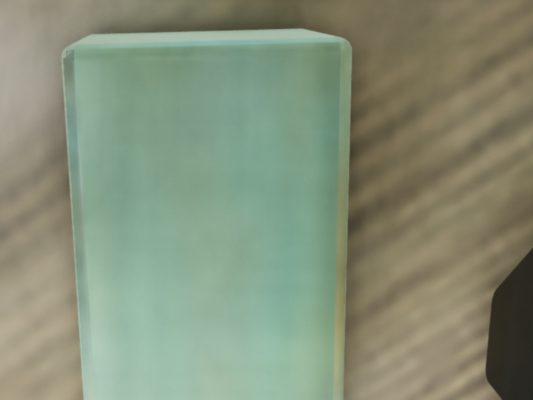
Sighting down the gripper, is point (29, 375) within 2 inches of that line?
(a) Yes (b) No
(a) Yes

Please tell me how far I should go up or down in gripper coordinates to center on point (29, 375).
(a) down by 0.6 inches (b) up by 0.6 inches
(a) down by 0.6 inches

